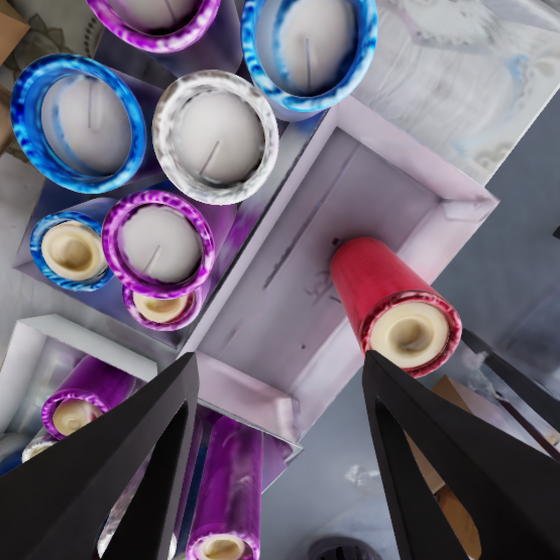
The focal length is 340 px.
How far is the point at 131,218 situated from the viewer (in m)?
0.154

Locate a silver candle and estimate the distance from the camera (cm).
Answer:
(196, 123), 14.4 cm

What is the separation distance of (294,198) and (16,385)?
288 mm

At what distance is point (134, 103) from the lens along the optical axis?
0.132m

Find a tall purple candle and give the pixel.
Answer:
[239,511]

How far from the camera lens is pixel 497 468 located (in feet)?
0.175

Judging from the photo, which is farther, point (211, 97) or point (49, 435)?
point (49, 435)

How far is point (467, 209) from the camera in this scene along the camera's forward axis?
236mm

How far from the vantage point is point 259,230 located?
9.15 inches

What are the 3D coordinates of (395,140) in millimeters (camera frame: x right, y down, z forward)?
(74, -89, 215)

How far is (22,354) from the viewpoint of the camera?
0.280 metres

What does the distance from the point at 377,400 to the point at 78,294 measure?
22.8 cm

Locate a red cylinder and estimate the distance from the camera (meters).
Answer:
[369,288], 0.189 meters

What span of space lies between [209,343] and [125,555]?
0.730 feet

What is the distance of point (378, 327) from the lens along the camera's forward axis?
175mm

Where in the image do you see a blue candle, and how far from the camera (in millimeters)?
[113, 112], 142 millimeters

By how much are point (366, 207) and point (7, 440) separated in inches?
15.33

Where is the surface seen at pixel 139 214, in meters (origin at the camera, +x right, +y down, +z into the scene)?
(-0.063, -0.030, 0.153)

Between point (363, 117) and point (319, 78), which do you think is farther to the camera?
point (363, 117)

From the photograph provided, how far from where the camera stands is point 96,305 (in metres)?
0.248

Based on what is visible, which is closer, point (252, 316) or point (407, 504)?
point (407, 504)
